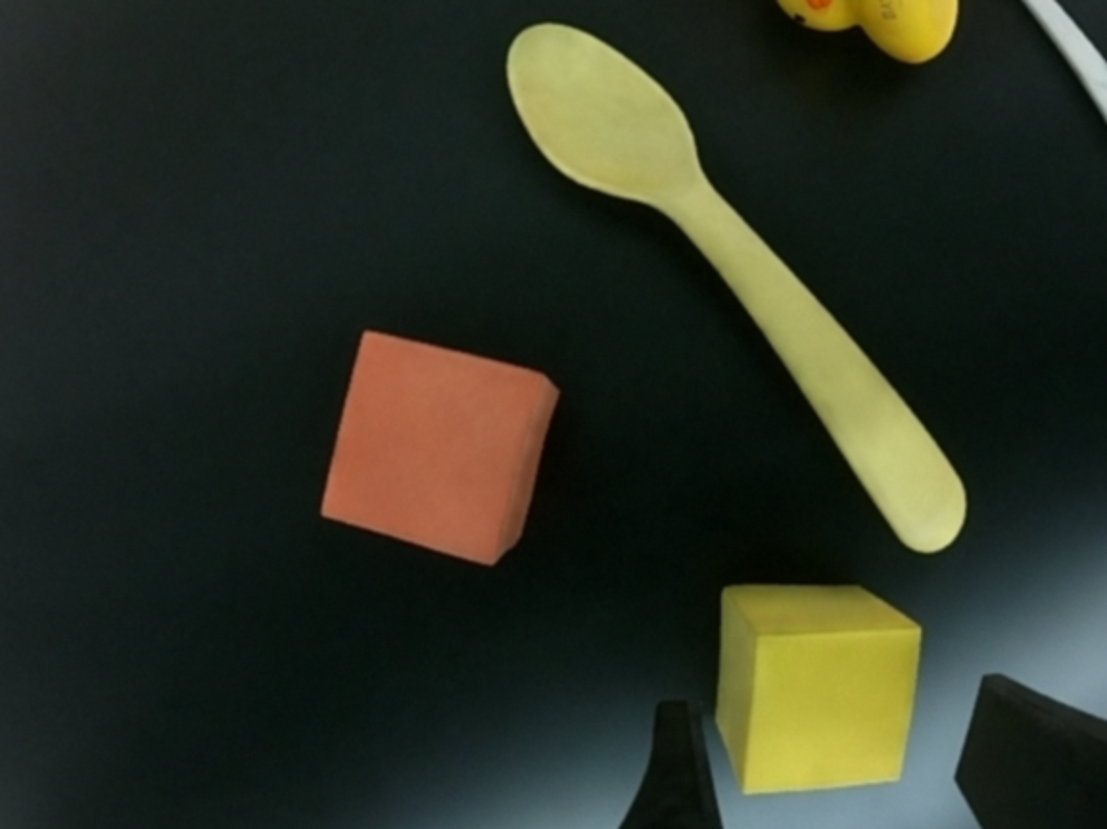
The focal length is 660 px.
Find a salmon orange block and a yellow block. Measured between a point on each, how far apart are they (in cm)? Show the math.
Salmon orange block: pixel (469, 467), depth ~ 11.2 cm
Yellow block: pixel (848, 680), depth ~ 11.6 cm
Difference in the image plane ~ 8.0 cm
Depth difference = 11.6 - 11.2 = 0.4 cm
Distance = sqrt(difference in the image plane**2 + depth difference**2) = sqrt(8.0**2 + 0.4**2) = 8.0 cm
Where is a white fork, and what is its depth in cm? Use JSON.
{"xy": [1094, 68], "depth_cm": 13.5}
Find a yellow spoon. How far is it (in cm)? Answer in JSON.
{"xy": [586, 104], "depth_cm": 13.8}
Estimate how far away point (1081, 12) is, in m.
0.139
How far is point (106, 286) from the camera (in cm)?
14.4
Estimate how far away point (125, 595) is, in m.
0.150
